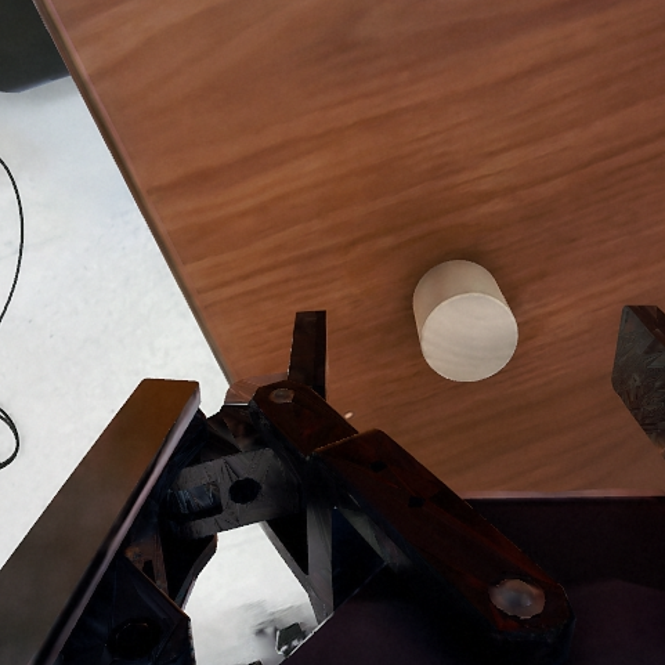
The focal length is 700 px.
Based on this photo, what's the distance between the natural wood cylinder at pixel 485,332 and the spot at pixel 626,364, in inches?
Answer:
Looks like 2.0 in.
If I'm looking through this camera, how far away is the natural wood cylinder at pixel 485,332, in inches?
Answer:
I'd estimate 8.0 in.
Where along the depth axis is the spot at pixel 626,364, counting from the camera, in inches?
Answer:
Maybe 6.2 in.
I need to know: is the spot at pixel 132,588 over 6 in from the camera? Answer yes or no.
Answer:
no
